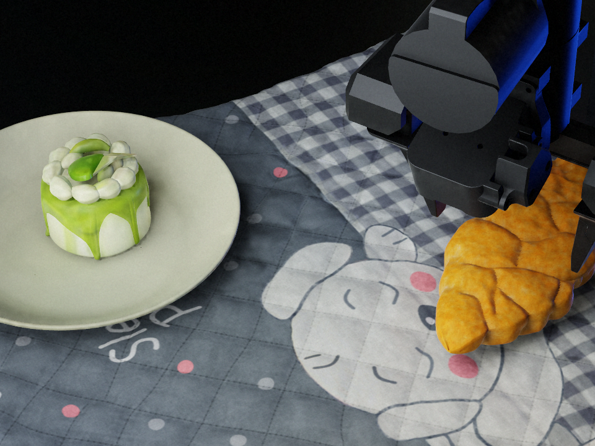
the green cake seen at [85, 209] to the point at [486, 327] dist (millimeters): 250
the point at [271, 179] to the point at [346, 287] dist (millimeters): 111
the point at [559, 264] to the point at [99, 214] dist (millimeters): 275
